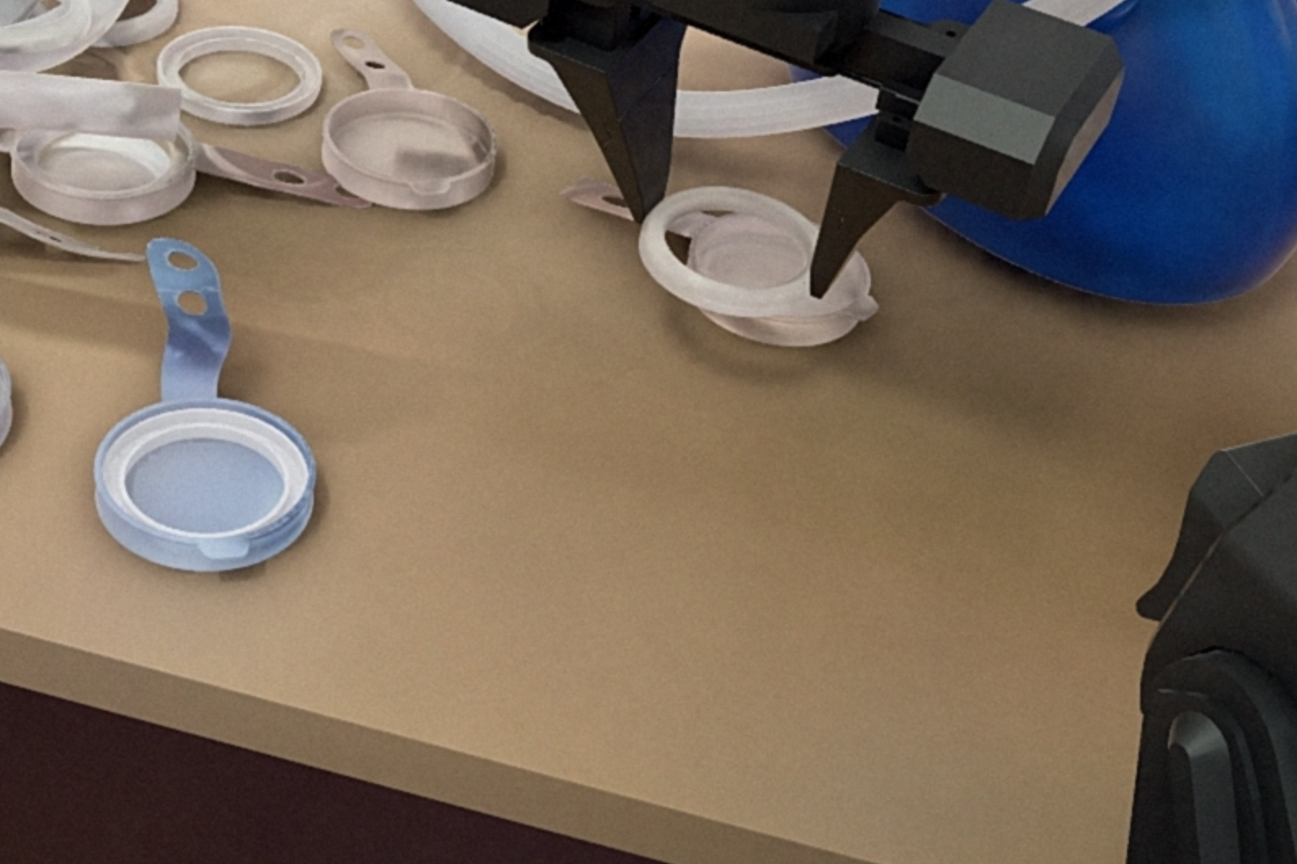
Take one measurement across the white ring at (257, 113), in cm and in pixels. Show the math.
True size ~ 6.0 cm
Edges: (156, 75), (321, 75)
Size in the image = 321 - 156 = 165 px
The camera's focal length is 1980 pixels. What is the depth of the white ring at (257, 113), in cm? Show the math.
Distance = focal length * true size / size in the image = 1980 * 6.0 / 165 = 72.0 cm
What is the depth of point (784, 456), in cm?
60.5
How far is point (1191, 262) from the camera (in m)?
0.651
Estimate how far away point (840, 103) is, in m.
0.669
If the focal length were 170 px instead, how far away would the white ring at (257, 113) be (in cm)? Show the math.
Distance = focal length * true size / size in the image = 170 * 6.0 / 165 = 6.2 cm
